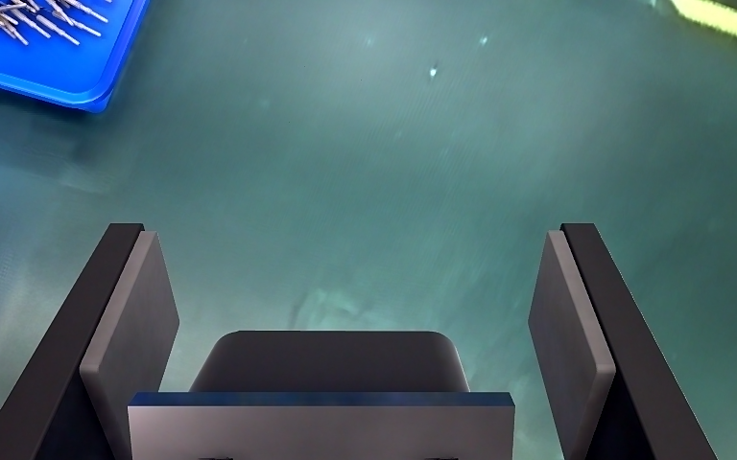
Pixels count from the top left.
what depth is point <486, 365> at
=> Approximately 50.6 cm.
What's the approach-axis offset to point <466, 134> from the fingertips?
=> About 38.8 cm.
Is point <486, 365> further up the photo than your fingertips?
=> No.
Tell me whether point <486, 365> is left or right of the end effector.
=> For point <486, 365>, it's right.
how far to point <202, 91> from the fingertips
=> I'd put it at 43.6 cm.
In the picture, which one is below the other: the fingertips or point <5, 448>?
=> In the picture, point <5, 448> is below the fingertips.
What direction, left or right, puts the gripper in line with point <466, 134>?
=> Easy: right.
